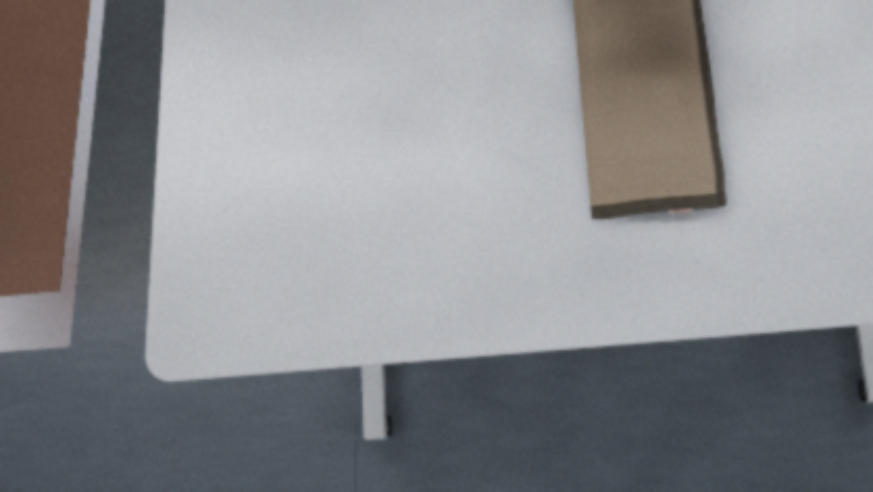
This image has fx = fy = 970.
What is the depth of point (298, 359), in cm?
122.0
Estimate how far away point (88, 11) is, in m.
2.35
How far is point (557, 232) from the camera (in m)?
1.23
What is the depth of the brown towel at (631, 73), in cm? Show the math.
Real size ≈ 16.9 cm
Opposite edges: (579, 78), (710, 66)
Size in the image = sqrt((710 - 579)^2 + (78 - 66)^2) = 132 px
Depth = focal length * real size / size in the image = 970 * 16.9 / 132 = 124.2 cm
